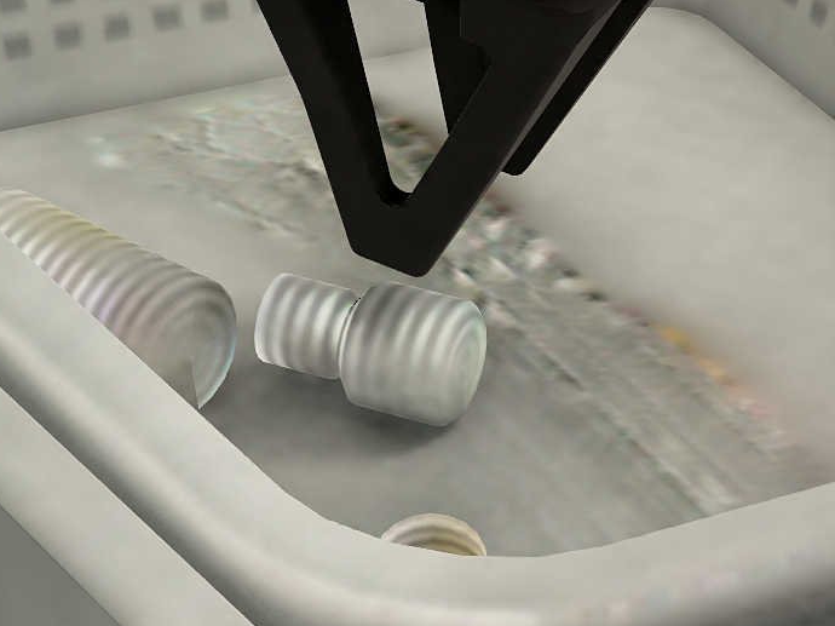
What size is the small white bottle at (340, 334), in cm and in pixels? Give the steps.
Real span ~ 4.3 cm
Opposite edges: (257, 313), (481, 370)
Span in pixels = sqrt((481 - 257)**2 + (370 - 313)**2) = 231 px
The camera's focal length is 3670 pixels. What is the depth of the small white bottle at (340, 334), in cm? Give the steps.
Distance from the camera = focal length * real span / span in pixels = 3670 * 4.3 / 231 = 68.3 cm
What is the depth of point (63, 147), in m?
0.775
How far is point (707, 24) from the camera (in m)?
0.835
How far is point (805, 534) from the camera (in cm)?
46.2
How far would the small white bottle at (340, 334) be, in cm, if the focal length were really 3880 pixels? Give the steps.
Distance from the camera = focal length * real span / span in pixels = 3880 * 4.3 / 231 = 72.2 cm
